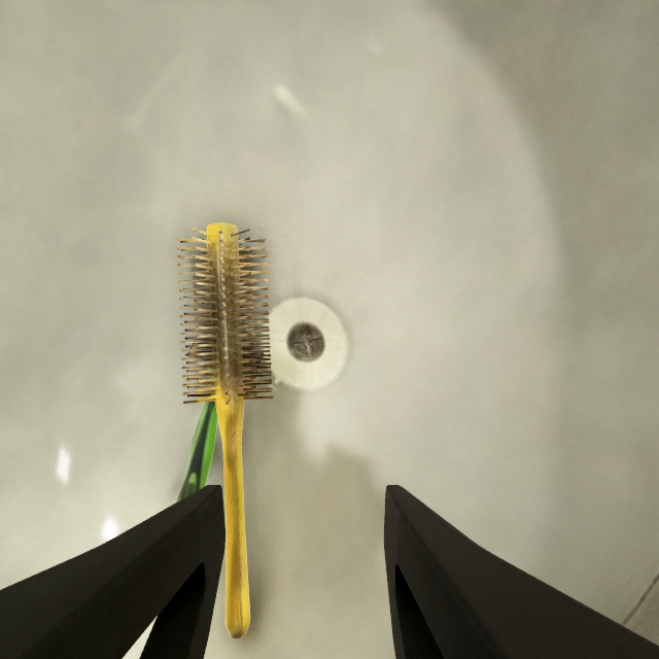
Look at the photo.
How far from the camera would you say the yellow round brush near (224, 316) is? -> 22.0 centimeters
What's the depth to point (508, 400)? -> 17.4 centimeters
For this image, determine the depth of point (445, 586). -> 4.9 centimeters
